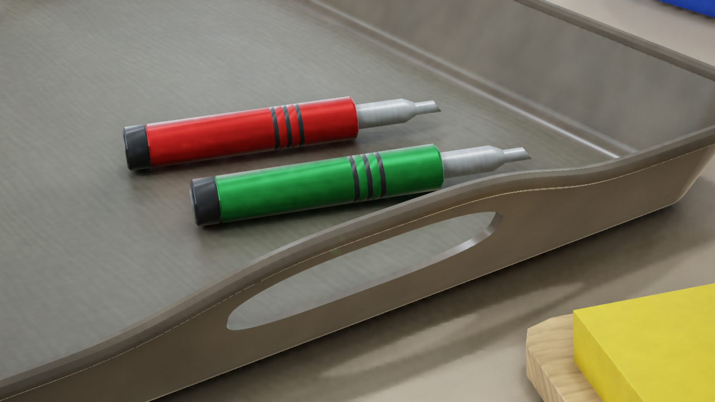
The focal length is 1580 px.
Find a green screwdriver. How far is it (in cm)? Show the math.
Location: (409, 172)
Edge pixels: (191, 203), (527, 153)
Size in pixels = √((527 − 191)² + (203 − 153)²) = 340 px
Actual size ≈ 10.3 cm
Depth = focal length × actual size ÷ size in pixels = 1580 × 10.3 ÷ 340 = 47.9 cm
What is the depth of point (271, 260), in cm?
35.8
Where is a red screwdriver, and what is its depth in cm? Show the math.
Location: (313, 115)
Edge pixels: (124, 149), (437, 106)
Size in pixels = √((437 − 124)² + (149 − 106)²) = 316 px
Actual size ≈ 10.2 cm
Depth = focal length × actual size ÷ size in pixels = 1580 × 10.2 ÷ 316 = 51.0 cm
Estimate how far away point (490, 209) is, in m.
0.398
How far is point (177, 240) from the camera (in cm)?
46.0
